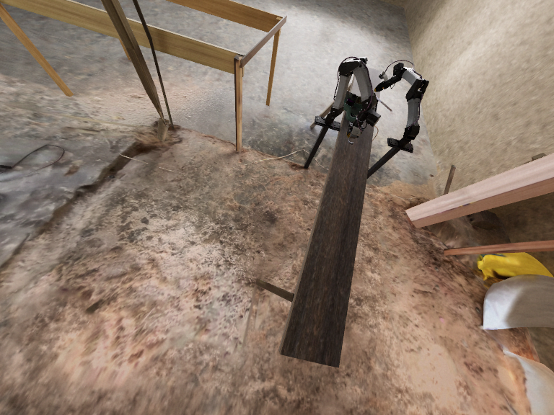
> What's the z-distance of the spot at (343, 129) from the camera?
The spot at (343, 129) sits about 4.5 ft away.
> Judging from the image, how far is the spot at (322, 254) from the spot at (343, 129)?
roughly 3.3 ft
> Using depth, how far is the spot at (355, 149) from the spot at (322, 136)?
Best guess: 1.0 ft.
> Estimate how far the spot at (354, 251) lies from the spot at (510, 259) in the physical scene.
They're about 5.2 ft apart.
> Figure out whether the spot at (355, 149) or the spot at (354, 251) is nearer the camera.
Pretty sure it's the spot at (354, 251).
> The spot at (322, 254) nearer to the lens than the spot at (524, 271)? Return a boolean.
true
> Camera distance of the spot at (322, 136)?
Roughly 4.8 ft from the viewpoint.
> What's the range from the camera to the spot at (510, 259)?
About 4.8 ft.
